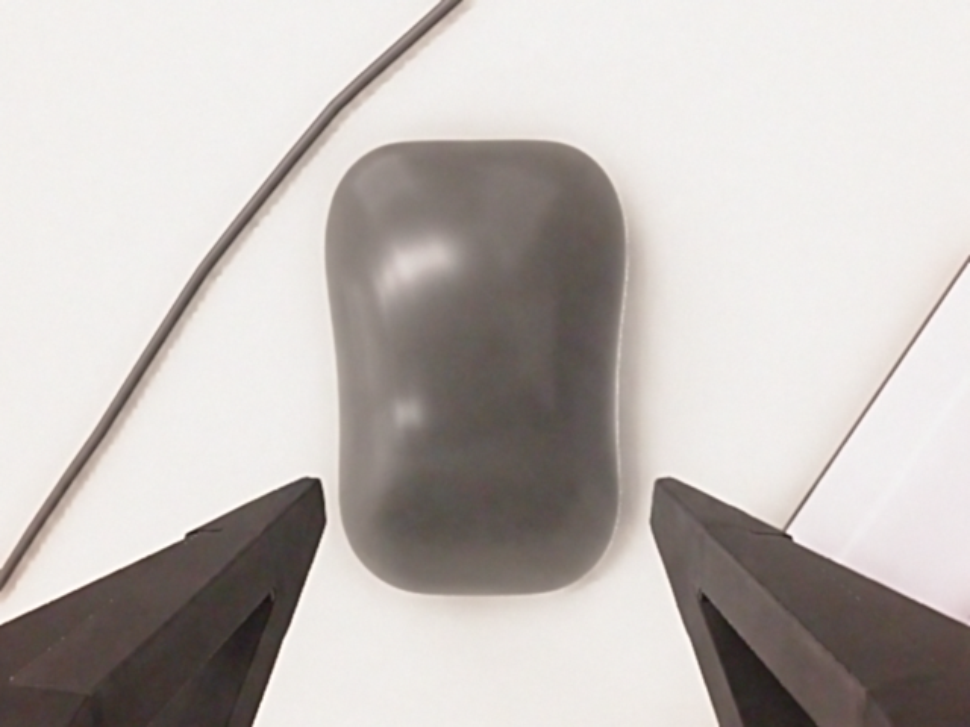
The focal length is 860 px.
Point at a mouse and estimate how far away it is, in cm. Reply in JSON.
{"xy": [514, 265], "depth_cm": 16.2}
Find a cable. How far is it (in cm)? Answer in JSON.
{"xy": [376, 67], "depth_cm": 18.5}
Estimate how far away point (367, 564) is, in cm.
19.9
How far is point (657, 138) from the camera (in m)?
0.191
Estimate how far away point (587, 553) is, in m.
0.195
